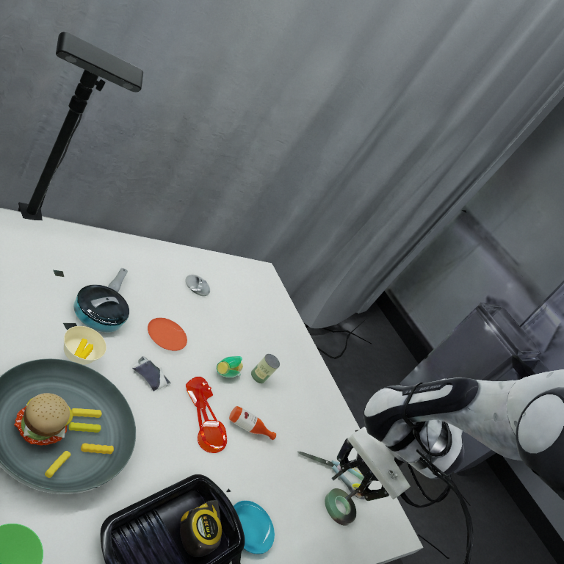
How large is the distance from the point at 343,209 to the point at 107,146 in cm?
111.1

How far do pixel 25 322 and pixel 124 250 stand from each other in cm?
37.4

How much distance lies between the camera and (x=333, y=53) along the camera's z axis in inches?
72.46

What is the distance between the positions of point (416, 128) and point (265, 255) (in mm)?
823

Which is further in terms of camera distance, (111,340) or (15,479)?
(111,340)

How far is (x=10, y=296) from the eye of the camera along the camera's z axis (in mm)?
1078

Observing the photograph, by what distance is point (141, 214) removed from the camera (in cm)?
202.5

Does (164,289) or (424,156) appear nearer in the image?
(164,289)

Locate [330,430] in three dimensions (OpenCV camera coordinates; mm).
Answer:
(117, 363, 1359)

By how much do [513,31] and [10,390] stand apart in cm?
212.0

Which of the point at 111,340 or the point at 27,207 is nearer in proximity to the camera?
the point at 111,340

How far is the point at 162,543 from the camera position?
0.902 meters

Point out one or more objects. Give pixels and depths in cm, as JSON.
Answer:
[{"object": "tape measure", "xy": [208, 533], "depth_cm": 91.9}, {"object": "toy burger", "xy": [45, 414], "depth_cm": 86.3}, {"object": "red ketchup bottle", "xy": [255, 427], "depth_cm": 118.0}, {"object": "small silver lid", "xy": [200, 285], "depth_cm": 143.8}]

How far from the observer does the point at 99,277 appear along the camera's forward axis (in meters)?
1.262

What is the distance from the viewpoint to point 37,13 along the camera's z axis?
1.360 metres

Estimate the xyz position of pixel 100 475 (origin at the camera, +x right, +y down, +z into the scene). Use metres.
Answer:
(-0.297, 0.317, 0.912)

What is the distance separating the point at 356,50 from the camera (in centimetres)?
187.5

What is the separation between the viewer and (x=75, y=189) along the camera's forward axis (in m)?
1.778
